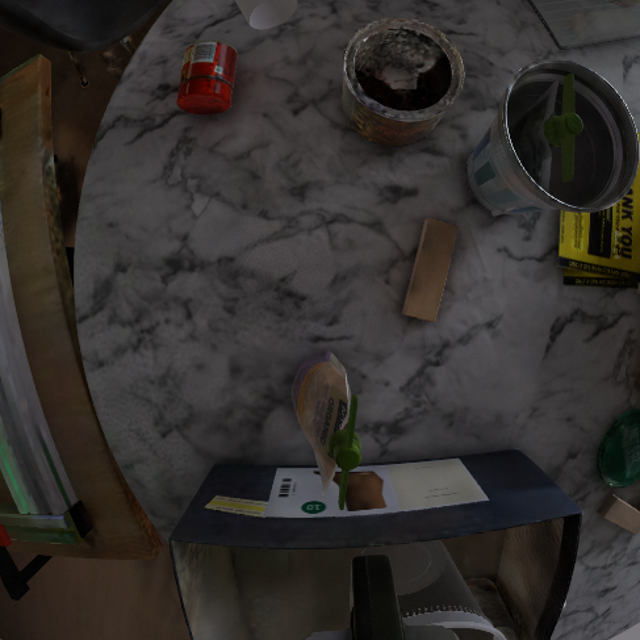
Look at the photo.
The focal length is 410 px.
the surface at x=120, y=329 distance along gripper axis: 22.1 cm
the clear bin seen at x=580, y=13 distance along gripper axis: 17.6 cm
the open can seen at x=384, y=108 distance along gripper axis: 16.8 cm
the surface at x=239, y=36 distance along gripper axis: 23.0 cm
the surface at x=208, y=457 distance along gripper axis: 21.8 cm
the clear bin seen at x=580, y=13 L-R distance from jaws: right by 20.1 cm
end effector centering move for the open can seen at x=384, y=108: right by 2.2 cm, up by 19.4 cm
vertical fingertip jog to the clear bin seen at x=580, y=13 in wrist frame: up by 31.3 cm
